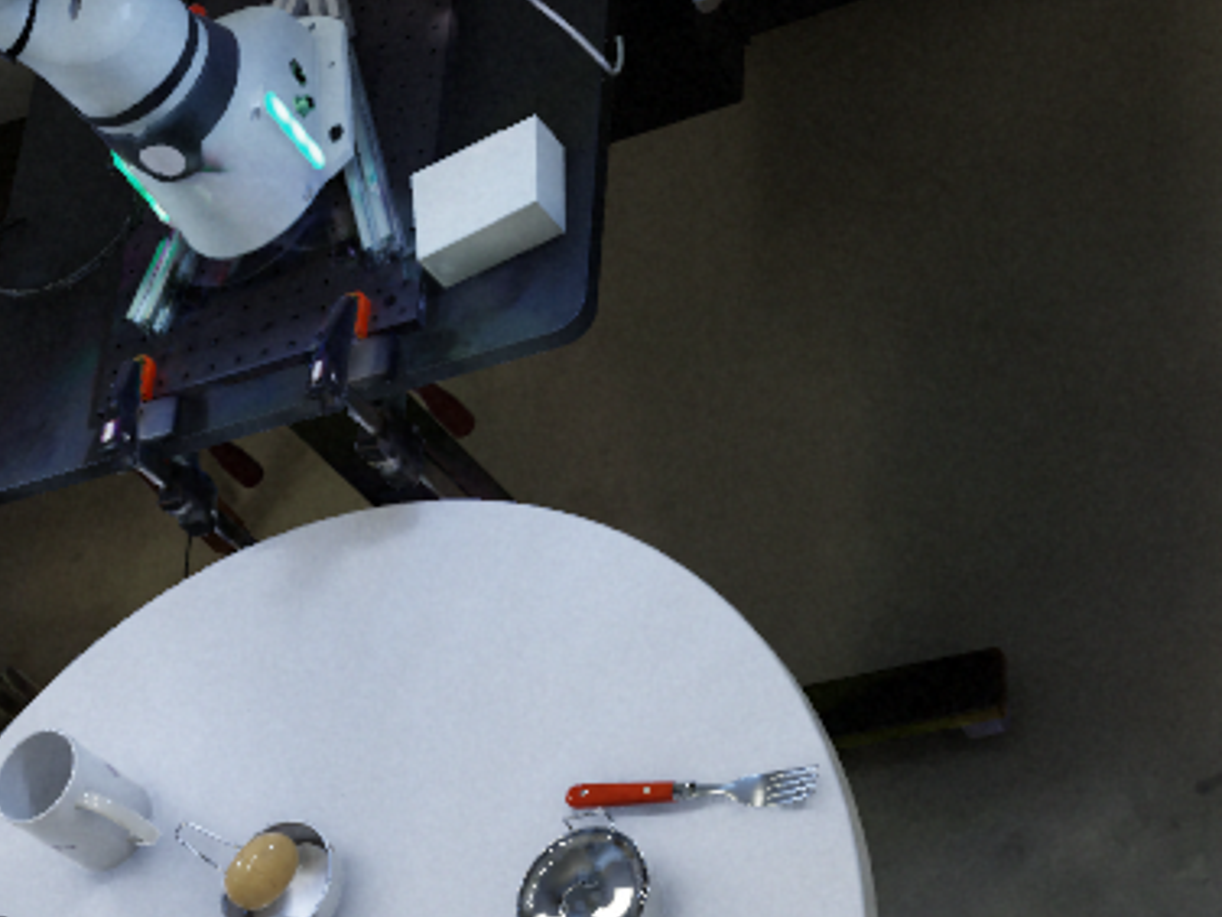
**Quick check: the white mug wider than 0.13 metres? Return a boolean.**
False

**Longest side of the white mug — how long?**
I make the white mug about 0.13 metres.

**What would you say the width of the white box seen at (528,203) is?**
Maybe 0.12 metres.

